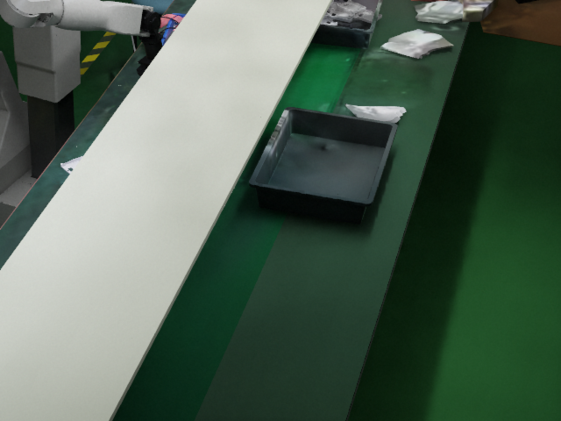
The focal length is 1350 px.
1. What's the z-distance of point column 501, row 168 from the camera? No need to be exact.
5.5 metres
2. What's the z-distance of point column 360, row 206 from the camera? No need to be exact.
3.8 metres
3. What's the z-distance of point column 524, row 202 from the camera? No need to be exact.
5.3 metres
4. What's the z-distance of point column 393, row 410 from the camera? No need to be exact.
4.3 metres
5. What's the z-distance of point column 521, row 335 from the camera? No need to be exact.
4.6 metres
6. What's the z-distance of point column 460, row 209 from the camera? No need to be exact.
5.3 metres
